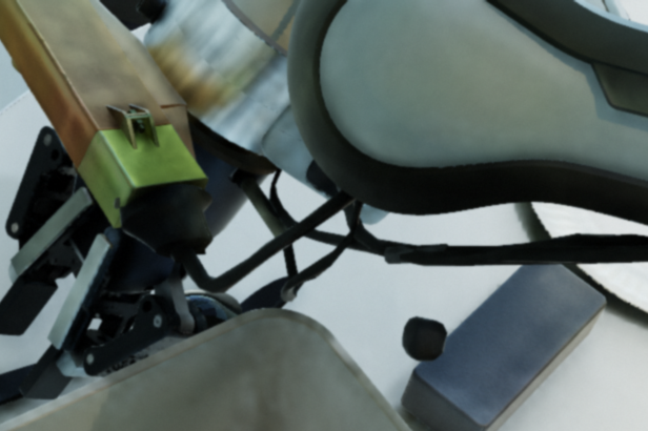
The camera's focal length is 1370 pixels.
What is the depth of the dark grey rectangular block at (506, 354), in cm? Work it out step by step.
Actual span ≈ 5.5 cm
Opposite edges: (468, 317), (539, 385)
Span in pixels = sqrt((539 - 468)^2 + (385 - 317)^2) = 98 px
Distance from the camera = focal length * actual span / span in pixels = 1370 * 5.5 / 98 = 76.9 cm
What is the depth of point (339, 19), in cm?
45.2
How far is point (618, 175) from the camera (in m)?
0.442
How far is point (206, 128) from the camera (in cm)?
59.1
